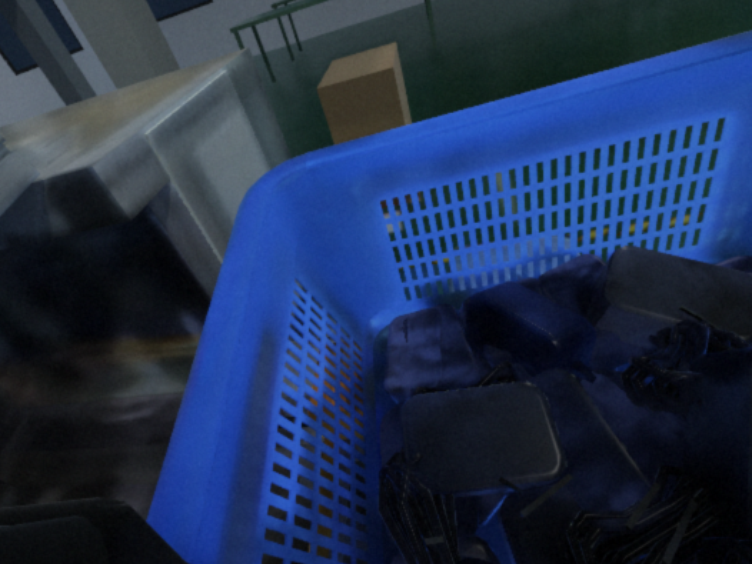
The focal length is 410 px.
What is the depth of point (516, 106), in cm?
21.4
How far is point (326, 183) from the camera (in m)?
0.239
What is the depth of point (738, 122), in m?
0.211
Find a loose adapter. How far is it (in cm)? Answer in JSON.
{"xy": [513, 447], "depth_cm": 15.4}
